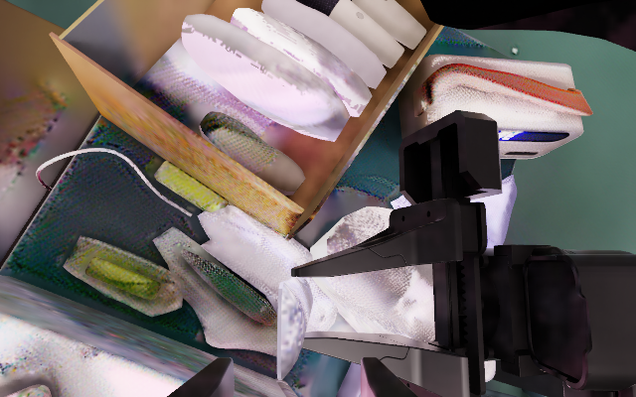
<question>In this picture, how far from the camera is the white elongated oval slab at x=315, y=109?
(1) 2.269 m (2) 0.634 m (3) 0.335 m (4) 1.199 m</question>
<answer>(3)</answer>
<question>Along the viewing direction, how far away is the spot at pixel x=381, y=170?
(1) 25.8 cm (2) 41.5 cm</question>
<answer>(2)</answer>
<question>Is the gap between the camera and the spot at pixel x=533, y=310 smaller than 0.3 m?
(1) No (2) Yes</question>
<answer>(2)</answer>
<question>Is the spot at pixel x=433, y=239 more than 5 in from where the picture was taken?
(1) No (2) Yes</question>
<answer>(2)</answer>
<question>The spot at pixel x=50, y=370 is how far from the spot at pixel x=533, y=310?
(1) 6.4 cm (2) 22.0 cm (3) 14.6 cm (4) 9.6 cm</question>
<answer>(2)</answer>
